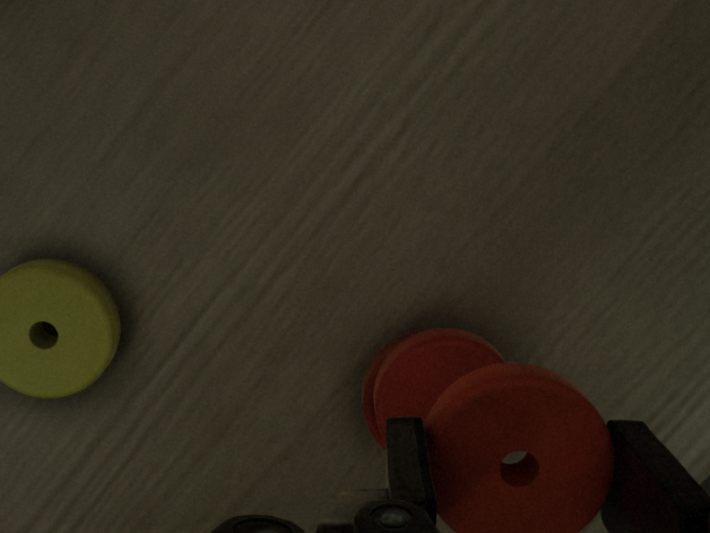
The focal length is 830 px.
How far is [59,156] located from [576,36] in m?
0.14

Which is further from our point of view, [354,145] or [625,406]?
[625,406]

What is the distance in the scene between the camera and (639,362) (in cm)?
23.3

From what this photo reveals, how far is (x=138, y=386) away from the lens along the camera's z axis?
22.9 cm

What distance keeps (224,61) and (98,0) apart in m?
0.03

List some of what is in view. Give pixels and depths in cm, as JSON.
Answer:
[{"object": "yellow disc", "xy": [0, 314], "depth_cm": 21.2}]

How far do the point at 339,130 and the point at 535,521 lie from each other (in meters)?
0.11

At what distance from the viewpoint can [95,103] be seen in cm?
21.1

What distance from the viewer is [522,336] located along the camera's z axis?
23.0 cm

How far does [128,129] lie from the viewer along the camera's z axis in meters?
0.21

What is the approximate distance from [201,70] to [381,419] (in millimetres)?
100

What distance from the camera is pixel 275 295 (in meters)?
0.22

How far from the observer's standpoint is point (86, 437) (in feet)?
0.76

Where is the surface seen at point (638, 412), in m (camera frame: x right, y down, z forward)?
(0.080, 0.041, 0.237)

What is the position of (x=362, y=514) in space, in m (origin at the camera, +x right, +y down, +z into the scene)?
(0.001, 0.036, 0.121)

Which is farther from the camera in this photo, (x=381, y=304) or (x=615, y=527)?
(x=381, y=304)

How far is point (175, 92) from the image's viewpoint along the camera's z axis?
8.30 inches

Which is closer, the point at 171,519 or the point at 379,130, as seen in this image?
the point at 379,130
